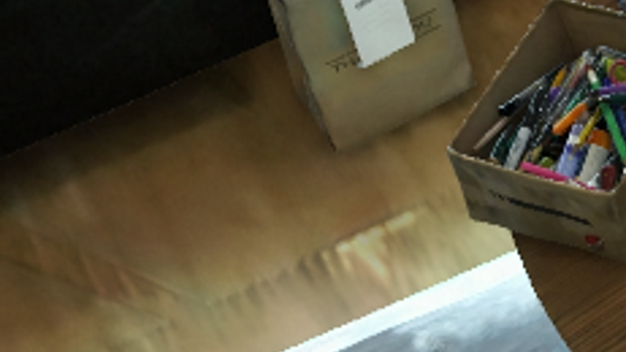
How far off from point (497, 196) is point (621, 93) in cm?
16.9

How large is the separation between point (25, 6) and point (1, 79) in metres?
0.126

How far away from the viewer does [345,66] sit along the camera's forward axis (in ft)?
18.954

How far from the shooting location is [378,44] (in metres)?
5.729

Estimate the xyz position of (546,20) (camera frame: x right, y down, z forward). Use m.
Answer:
(0.244, -0.163, 4.456)

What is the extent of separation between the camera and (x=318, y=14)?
5678 millimetres

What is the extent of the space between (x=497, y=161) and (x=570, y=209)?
13.2 cm

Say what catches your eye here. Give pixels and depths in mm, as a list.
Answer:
- cardboard box [546, 204]: 4321 mm
- paper bag [364, 1]: 5666 mm

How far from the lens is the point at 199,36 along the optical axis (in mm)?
5917

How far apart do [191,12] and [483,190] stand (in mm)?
1570

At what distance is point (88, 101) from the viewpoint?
5.924m

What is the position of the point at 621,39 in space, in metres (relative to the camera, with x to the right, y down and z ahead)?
(0.324, -0.143, 4.457)

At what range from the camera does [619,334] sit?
14.010 ft

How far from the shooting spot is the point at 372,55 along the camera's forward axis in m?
5.740

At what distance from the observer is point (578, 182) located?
4.319 meters
